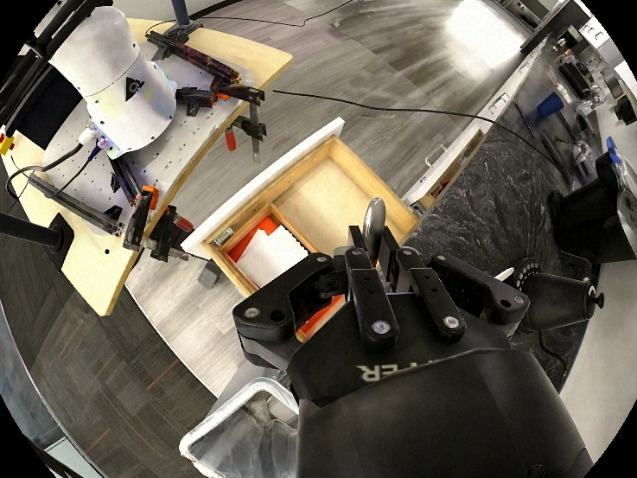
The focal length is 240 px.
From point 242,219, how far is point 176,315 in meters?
0.963

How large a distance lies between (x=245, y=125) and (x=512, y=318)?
0.531 metres

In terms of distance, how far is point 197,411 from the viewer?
1.016 metres

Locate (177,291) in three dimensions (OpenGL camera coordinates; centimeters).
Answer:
(-75.1, -28.0, -113.4)

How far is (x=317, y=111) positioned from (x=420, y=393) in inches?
64.69

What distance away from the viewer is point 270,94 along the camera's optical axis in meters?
1.422

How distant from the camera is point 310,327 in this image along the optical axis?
510 millimetres

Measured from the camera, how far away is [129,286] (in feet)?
3.574

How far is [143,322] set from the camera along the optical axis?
1066mm

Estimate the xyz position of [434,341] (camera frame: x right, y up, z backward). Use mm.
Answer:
(39, -34, -71)

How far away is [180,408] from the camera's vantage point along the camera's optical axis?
3.283 ft

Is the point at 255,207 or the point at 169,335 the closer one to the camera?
the point at 255,207

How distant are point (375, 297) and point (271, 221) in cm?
47.7

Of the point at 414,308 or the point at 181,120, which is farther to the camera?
the point at 181,120

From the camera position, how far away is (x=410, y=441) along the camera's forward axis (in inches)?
1.06

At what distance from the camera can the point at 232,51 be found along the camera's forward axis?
43.6cm

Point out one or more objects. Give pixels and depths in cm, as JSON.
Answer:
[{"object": "black electric kettle", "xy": [560, 295], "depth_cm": 31.5}]

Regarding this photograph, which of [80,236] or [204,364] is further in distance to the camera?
[204,364]
